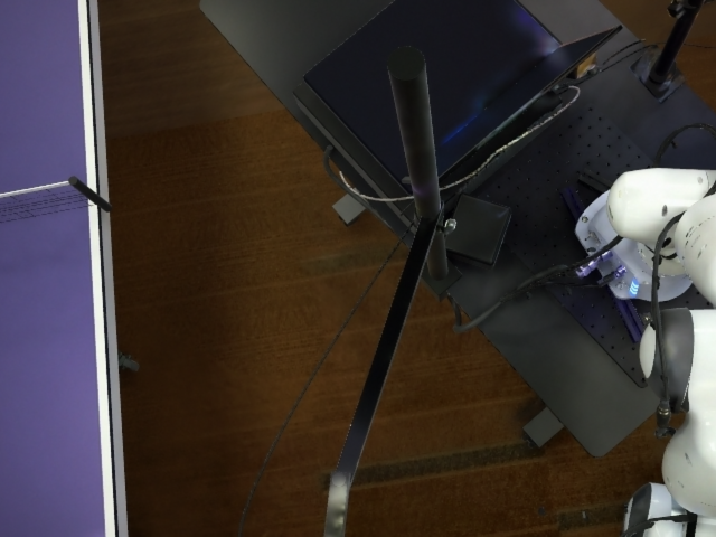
Could you estimate how far the small computer near x=479, y=235 is from the camera? Spell it out.
Answer:
one hundred sixty-eight centimetres
Could you estimate how far pixel x=651, y=41 is from the camera? Spell it out.
Answer:
two hundred sixty-seven centimetres
Could you estimate how far pixel x=689, y=220 is from the camera? Spell it out.
Answer:
one hundred nineteen centimetres
Could you estimate how far pixel x=236, y=368 is from the camera? Spell it out.
Answer:
two hundred fifty-seven centimetres
Could you estimate how far pixel x=529, y=525 is from the camera? Spell it out.
Answer:
two hundred forty centimetres
